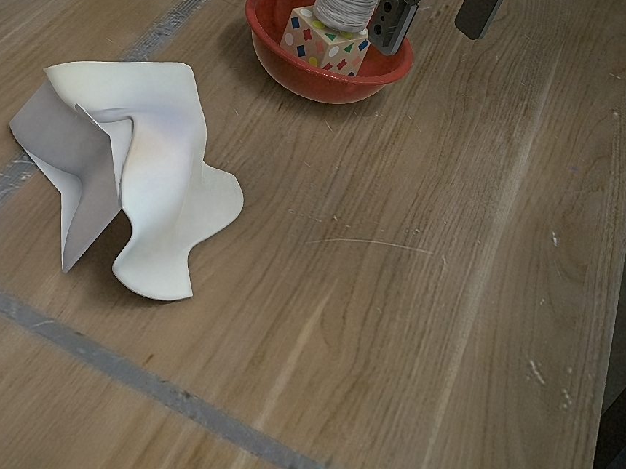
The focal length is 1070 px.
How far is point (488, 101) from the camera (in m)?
1.086
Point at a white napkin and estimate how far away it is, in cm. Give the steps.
Position in the image: (105, 133)
Edge pixels: (90, 61), (177, 300)
Size in pixels = √((177 - 90)² + (300 - 61)²) = 254 px
True size ≈ 19.1 cm
Distance from the camera = focal length × true size / size in pixels = 1070 × 19.1 / 254 = 80.5 cm
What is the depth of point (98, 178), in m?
0.777
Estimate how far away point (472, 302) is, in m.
0.842
